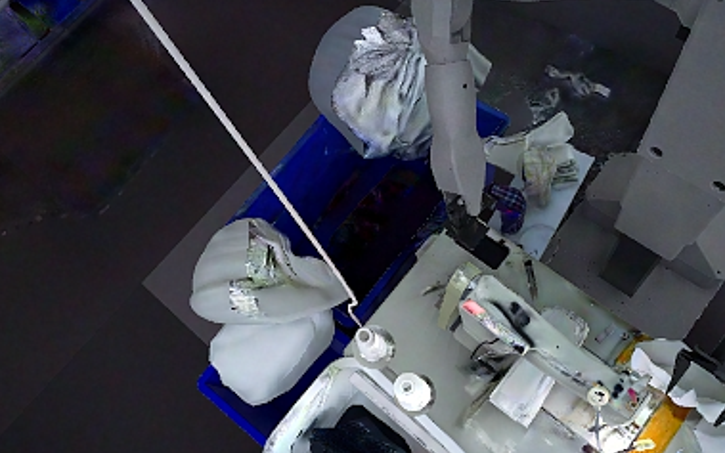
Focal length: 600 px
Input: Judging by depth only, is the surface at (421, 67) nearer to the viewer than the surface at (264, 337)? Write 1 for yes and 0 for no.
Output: 0
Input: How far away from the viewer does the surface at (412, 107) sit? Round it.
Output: 2.0 m
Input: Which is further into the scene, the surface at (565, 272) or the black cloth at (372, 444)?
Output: The surface at (565, 272)
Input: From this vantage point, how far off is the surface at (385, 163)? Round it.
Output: 2.5 m
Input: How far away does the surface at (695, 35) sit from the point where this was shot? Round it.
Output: 0.8 m
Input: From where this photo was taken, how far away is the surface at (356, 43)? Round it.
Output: 1.9 m
